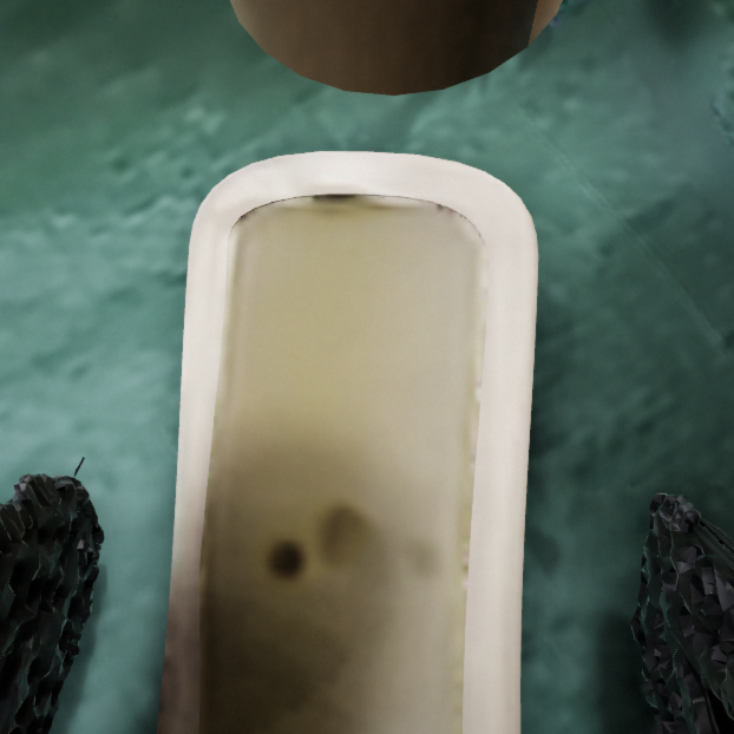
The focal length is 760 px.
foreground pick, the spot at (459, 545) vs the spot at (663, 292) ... The spot at (459, 545)
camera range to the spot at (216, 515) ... 9.8 cm
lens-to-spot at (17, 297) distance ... 12.6 cm
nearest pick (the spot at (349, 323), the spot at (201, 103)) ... The spot at (349, 323)
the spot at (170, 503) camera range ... 11.5 cm
